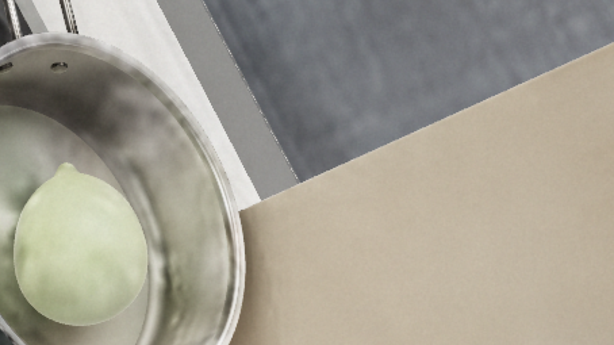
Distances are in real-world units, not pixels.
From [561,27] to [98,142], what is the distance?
15.5 cm

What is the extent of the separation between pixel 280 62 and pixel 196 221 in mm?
145

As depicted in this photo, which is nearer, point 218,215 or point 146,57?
point 218,215

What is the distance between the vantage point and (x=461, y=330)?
1.747ft

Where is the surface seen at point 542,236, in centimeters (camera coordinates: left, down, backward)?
(-5.8, 1.6, -50.9)

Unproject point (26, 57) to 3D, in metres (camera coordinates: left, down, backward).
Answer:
(0.072, -0.029, -0.523)

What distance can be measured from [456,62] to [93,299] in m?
0.190

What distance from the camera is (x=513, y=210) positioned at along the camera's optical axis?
1.675 feet

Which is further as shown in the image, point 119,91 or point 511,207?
point 119,91

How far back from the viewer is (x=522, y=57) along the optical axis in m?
0.639

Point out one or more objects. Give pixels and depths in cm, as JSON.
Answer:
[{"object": "green rounded toy", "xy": [73, 213], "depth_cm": 50.6}, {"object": "silver metal pot", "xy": [165, 334], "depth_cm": 54.9}]

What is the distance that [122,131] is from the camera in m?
0.558

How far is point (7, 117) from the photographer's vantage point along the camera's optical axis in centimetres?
53.9

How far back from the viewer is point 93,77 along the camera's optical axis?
54.3 centimetres

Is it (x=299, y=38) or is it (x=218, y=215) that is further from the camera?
(x=299, y=38)

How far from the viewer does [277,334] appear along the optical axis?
0.567 meters

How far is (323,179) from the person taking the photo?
0.538 meters

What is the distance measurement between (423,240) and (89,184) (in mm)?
87
